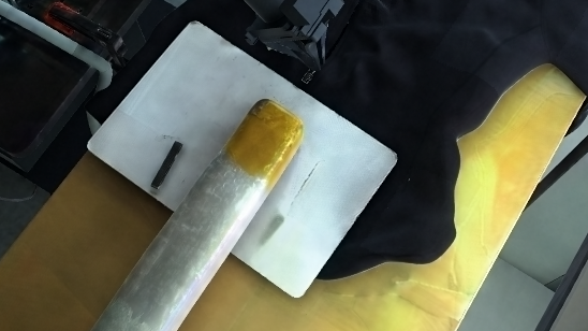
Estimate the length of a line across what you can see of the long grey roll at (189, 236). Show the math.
Real size ≈ 7.1 cm
Endpoints: (167, 221), (224, 260)
Size in pixels = √((224 − 167)² + (260 − 221)²) = 69 px
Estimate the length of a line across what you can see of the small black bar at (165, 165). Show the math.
Real size ≈ 5.8 cm
Endpoints: (154, 188), (179, 142)
Size in pixels = √((179 − 154)² + (188 − 142)²) = 52 px
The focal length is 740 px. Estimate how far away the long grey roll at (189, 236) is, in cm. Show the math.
Distance from the camera = focal length × real size / size in pixels = 740 × 7.1 / 69 = 76.1 cm
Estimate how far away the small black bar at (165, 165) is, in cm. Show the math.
Distance from the camera = focal length × real size / size in pixels = 740 × 5.8 / 52 = 82.5 cm
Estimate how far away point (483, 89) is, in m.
0.834
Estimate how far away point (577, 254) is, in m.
0.647
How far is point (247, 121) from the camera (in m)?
0.787
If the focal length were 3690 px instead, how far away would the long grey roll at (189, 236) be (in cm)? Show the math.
Distance from the camera = focal length × real size / size in pixels = 3690 × 7.1 / 69 = 379.7 cm
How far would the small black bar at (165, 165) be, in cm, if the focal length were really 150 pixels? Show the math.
Distance from the camera = focal length × real size / size in pixels = 150 × 5.8 / 52 = 16.7 cm
